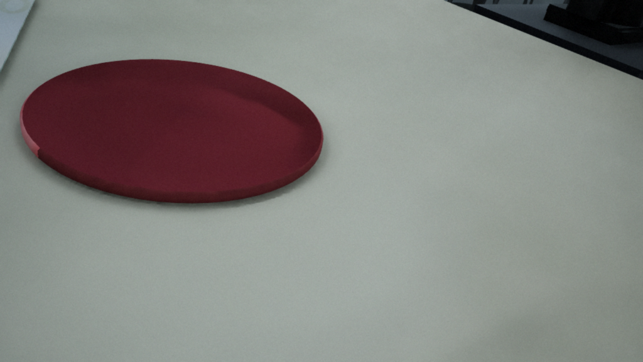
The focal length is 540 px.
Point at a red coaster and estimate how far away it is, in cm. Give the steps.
Position in the image: (147, 134)
Edge pixels: (19, 118), (322, 143)
Size in pixels = sqrt((322 - 19)^2 + (143 - 118)^2) = 304 px
True size: about 8.6 cm
Depth = focal length * true size / size in pixels = 540 * 8.6 / 304 = 15.3 cm
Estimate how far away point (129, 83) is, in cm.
17.7
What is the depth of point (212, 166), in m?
0.144
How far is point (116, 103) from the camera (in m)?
0.164
